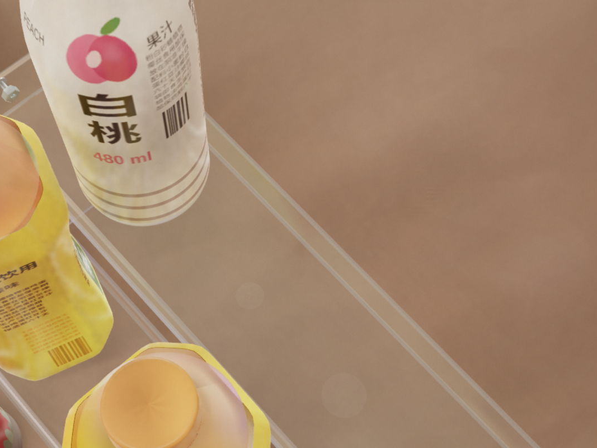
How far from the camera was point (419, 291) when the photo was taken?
2.018 ft

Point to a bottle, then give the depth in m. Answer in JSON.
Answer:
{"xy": [139, 153], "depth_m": 0.380}

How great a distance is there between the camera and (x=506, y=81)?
0.68m

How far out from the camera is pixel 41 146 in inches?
14.88

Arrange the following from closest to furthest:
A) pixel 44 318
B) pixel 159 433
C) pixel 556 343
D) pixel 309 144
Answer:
pixel 159 433, pixel 44 318, pixel 556 343, pixel 309 144

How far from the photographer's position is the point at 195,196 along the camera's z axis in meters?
0.45

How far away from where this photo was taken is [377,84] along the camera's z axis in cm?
67.1

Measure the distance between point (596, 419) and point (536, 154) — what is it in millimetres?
178

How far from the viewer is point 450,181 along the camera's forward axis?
646mm

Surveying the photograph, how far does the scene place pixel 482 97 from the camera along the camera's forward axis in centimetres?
67.1

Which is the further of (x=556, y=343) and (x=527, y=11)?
(x=527, y=11)

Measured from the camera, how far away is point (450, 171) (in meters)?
0.65

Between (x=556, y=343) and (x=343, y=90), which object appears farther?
(x=343, y=90)

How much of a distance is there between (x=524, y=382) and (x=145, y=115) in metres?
0.34

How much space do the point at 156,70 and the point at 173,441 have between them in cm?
12.9

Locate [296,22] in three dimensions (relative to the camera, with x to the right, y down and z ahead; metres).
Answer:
(-0.002, -0.142, 0.688)

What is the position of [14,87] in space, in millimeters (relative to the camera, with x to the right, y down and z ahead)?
(-135, -65, 463)

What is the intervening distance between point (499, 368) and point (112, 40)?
0.37 metres
